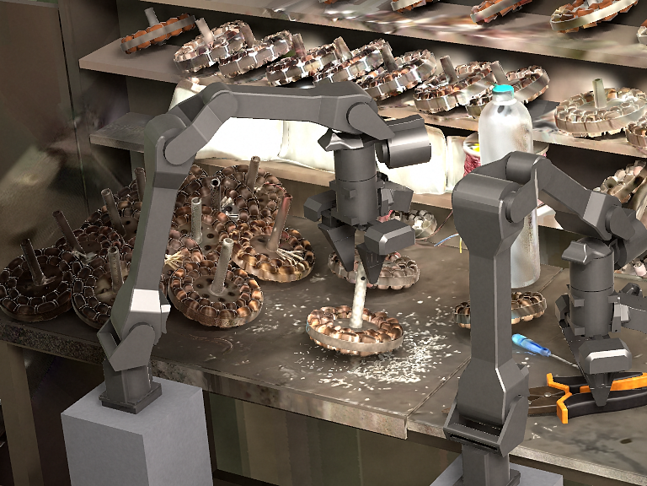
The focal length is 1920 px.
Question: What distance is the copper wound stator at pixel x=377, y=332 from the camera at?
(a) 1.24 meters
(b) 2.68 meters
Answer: b

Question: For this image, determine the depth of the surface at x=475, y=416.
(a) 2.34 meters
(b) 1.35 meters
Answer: a

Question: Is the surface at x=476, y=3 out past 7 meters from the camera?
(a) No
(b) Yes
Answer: a

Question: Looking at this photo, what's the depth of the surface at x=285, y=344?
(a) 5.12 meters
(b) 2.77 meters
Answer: b

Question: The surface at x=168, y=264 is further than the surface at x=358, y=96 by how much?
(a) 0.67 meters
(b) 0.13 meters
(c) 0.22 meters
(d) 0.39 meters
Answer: d

